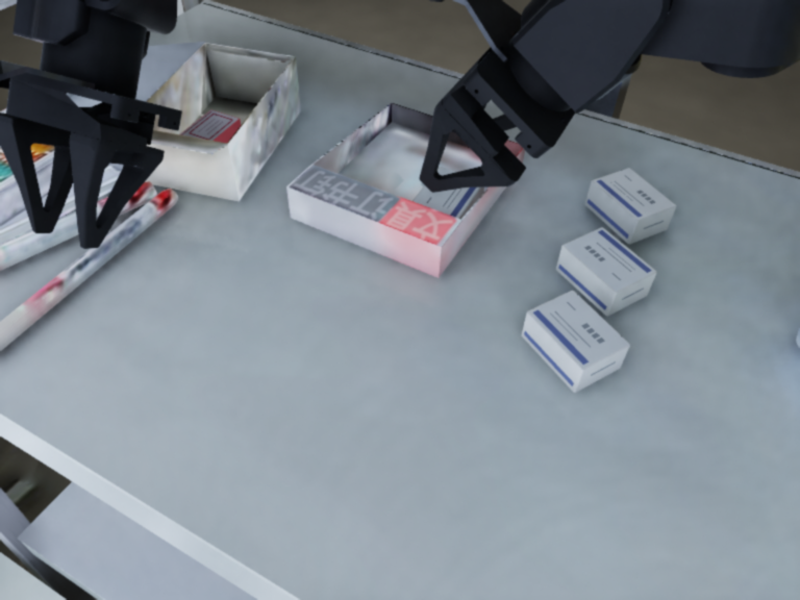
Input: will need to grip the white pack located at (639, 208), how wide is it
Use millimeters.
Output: 64
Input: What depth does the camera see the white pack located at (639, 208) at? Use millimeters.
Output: 498
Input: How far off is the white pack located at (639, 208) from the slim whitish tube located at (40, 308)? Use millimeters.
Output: 424
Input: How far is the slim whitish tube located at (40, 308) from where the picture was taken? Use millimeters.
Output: 439
